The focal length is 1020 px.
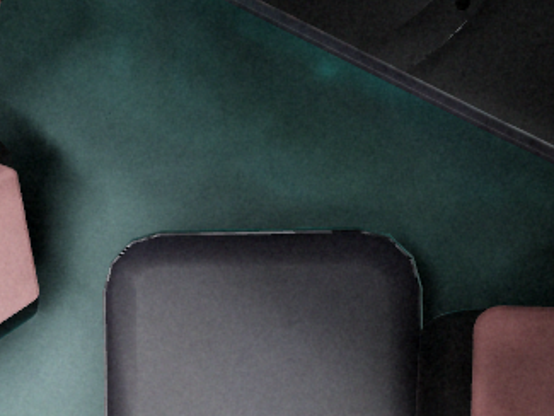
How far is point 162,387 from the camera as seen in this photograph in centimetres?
12.7

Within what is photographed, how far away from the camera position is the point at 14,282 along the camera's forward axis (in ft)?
0.397

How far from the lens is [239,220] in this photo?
0.458 ft

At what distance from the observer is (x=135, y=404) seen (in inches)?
4.99

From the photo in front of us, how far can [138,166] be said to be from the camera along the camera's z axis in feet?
0.460

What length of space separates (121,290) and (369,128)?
0.131 feet

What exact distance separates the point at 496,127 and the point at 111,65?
52 millimetres

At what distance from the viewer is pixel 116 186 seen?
0.140 metres

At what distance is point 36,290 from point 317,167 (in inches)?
1.63

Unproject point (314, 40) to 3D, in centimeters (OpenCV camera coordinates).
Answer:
(0.5, -2.2, 14.1)

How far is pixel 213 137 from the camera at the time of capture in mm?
140

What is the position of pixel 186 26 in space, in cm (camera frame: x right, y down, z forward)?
(-1.2, -2.5, 14.1)

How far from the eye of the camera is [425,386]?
119 mm

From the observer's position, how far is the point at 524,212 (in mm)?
140

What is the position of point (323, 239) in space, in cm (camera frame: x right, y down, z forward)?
(0.6, 0.4, 12.9)

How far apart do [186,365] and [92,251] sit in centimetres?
2.3
